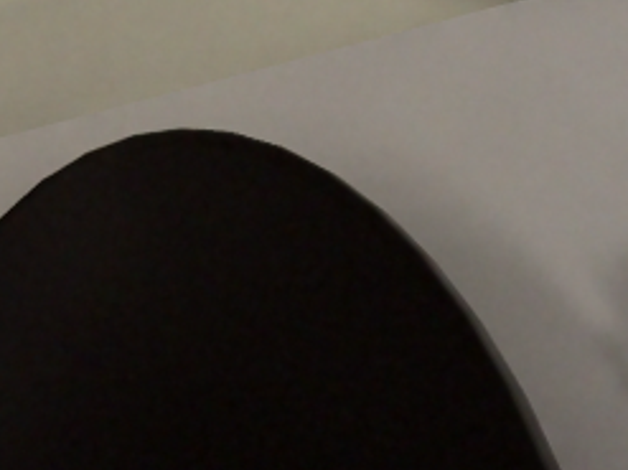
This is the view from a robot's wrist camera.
Of pixel (397,110) and pixel (19,420), the one with the larger depth is pixel (397,110).
Relative to the camera, pixel (24,367) sits at a depth of 0.126 m.
Of pixel (324,54) and pixel (530,433), nearest the camera position is pixel (530,433).
Along the camera's viewing axis, pixel (476,189) is 0.182 m out.
As the crow flies, pixel (476,189) to pixel (397,110) is 0.015 m.
The photo places pixel (270,415) at a depth of 0.125 m.
